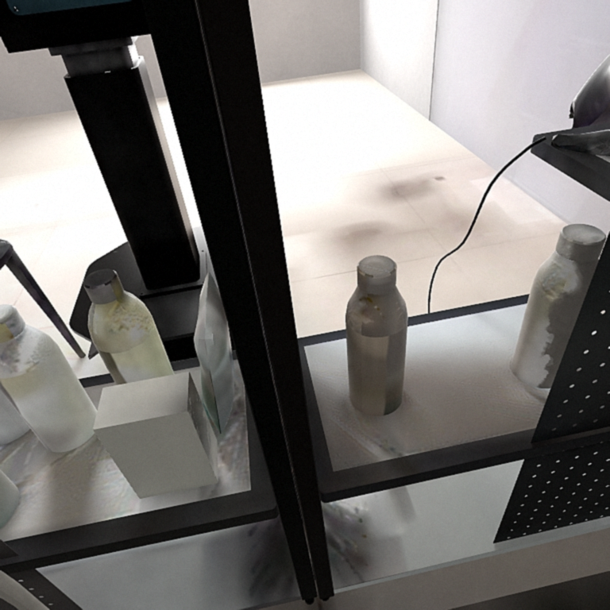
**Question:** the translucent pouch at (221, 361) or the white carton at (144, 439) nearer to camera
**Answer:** The white carton

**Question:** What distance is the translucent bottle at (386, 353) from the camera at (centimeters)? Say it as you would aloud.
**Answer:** Fifty-nine centimetres

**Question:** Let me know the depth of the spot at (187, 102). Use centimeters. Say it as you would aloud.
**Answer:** Twenty-eight centimetres

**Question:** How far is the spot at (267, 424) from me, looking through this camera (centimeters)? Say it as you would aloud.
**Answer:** Forty-eight centimetres

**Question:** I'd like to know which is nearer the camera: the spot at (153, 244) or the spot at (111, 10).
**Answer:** The spot at (111, 10)

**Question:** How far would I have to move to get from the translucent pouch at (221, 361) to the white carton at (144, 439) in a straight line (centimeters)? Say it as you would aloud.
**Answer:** Fourteen centimetres

